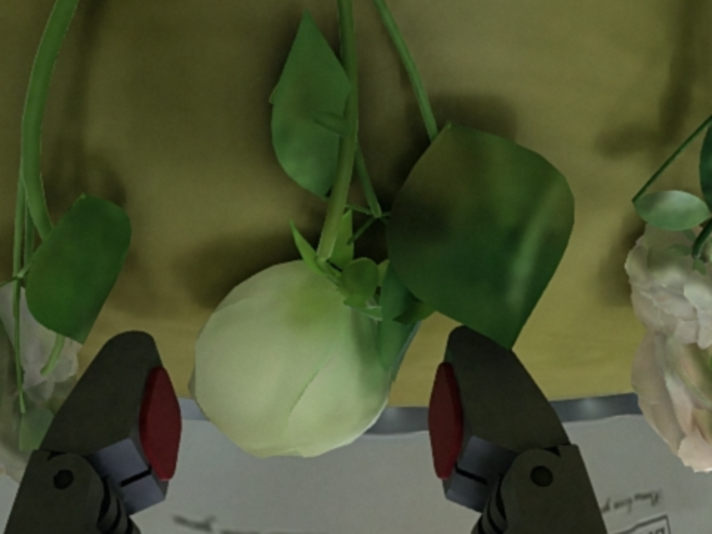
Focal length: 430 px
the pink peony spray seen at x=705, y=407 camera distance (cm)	11.3
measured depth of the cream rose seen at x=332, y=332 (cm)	11.4
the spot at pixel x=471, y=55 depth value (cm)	8.9
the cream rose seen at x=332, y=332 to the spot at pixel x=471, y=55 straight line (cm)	7.9
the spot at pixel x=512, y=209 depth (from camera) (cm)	9.5
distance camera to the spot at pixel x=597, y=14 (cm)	7.9
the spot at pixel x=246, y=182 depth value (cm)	11.4
